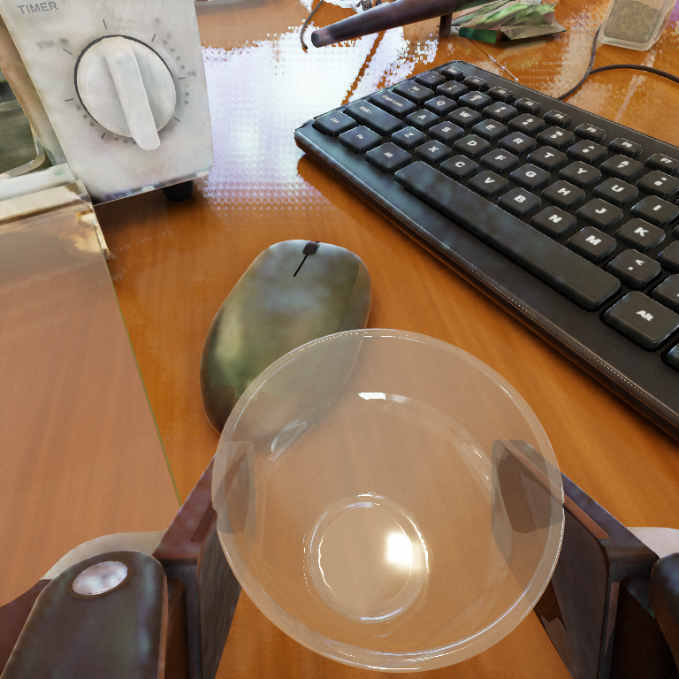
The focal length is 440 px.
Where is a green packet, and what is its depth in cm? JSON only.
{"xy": [523, 27], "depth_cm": 37.9}
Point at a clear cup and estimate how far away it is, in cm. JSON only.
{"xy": [457, 482], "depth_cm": 9.4}
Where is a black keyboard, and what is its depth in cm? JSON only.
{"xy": [426, 139], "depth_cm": 24.5}
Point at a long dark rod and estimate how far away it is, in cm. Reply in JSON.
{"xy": [339, 34], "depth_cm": 30.8}
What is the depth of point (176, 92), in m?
0.19
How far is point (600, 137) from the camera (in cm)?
23.1
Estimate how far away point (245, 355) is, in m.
0.14
